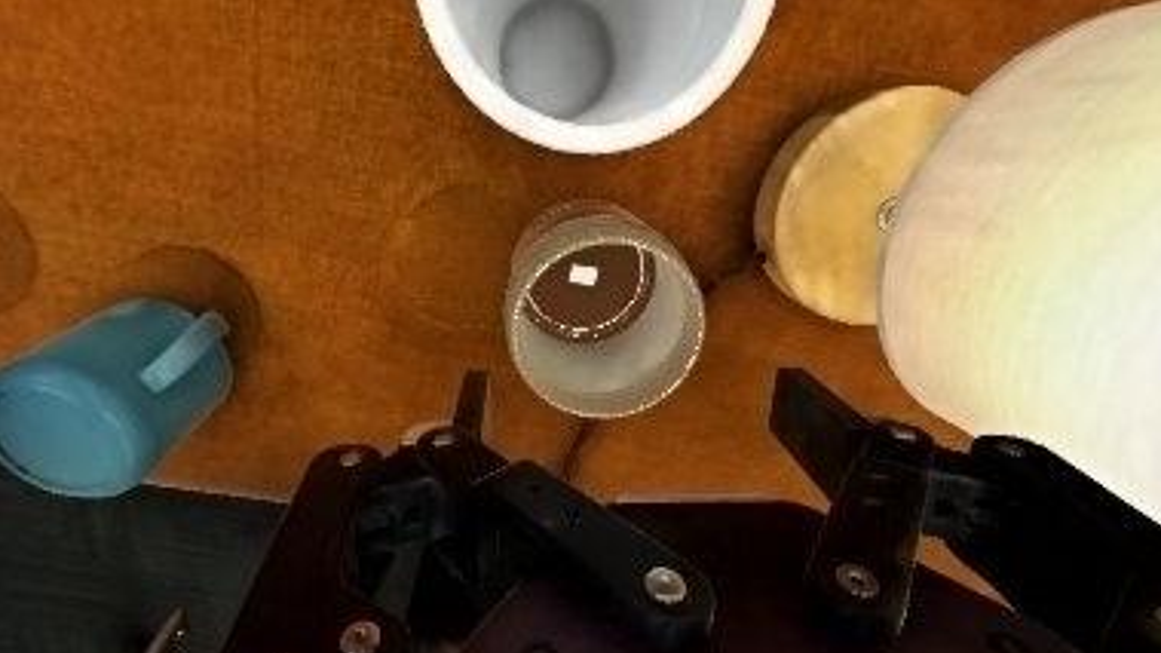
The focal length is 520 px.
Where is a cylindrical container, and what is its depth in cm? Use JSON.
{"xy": [617, 277], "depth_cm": 30.2}
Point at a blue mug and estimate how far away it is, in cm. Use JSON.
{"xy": [99, 397], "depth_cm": 24.3}
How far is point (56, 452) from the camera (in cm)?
25.6
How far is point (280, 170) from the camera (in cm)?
28.7
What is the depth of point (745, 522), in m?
0.090
